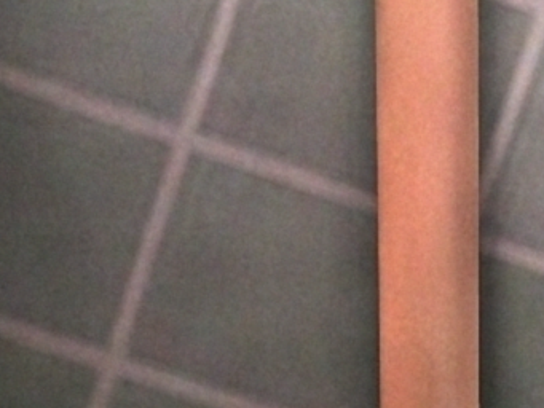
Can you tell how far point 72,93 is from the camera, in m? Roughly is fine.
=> I'd say 0.19 m.
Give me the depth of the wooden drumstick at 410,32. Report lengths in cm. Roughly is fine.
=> It's roughly 17 cm from the lens.
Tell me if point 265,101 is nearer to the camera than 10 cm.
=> no
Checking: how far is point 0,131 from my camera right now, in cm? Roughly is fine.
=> 19 cm.
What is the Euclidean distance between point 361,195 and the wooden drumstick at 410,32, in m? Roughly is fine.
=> approx 0.03 m
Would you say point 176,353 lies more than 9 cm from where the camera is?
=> yes
